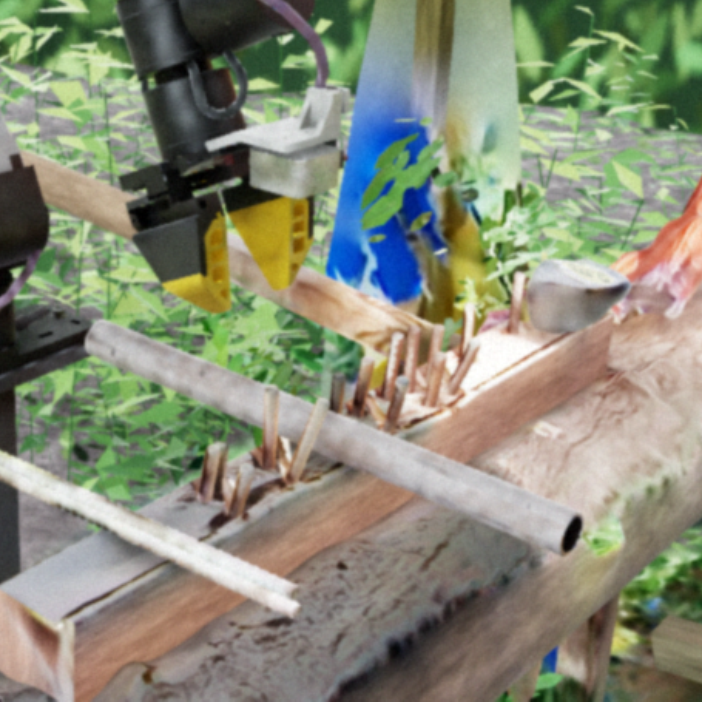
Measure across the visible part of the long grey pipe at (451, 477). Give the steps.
Real size ≈ 2.6 cm
Edge pixels: (441, 504), (458, 462)
Apparent size = √((458 - 441)² + (504 - 462)²) = 45 px
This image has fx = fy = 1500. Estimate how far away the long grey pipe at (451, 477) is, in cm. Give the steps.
Distance = focal length · real size / apparent size = 1500 · 2.6 / 45 = 86.7 cm
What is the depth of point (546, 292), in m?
1.137
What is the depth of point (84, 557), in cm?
82.4
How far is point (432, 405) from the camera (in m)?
1.027
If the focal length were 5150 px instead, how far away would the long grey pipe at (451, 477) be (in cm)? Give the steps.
Distance = focal length · real size / apparent size = 5150 · 2.6 / 45 = 297.6 cm
